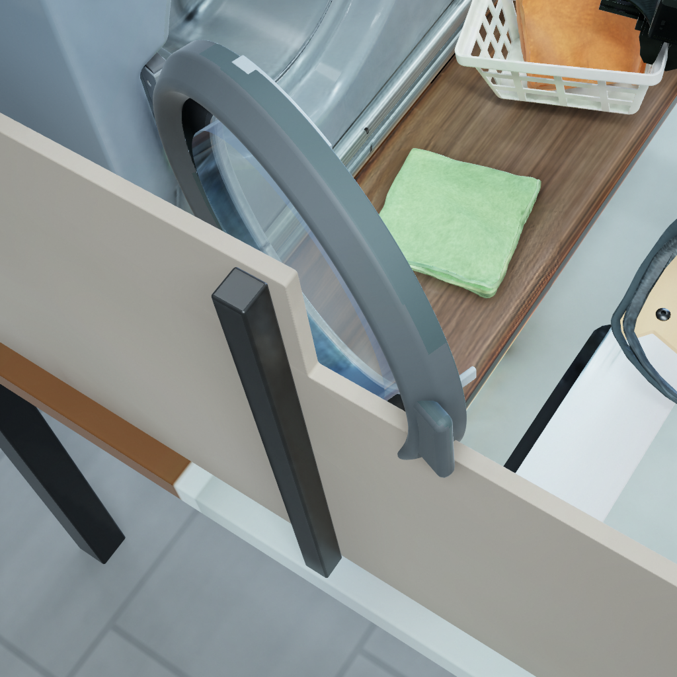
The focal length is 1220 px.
How far into the scene is the light green towel located at (437, 221), counting from the camera? In mm, please.
893
If I'm looking through this camera, how far away is the white basket located at (597, 100)? In mm, please.
887
Which object lies further away from the lens, the spot at pixel (243, 129) or the spot at pixel (72, 95)?
spot at pixel (72, 95)
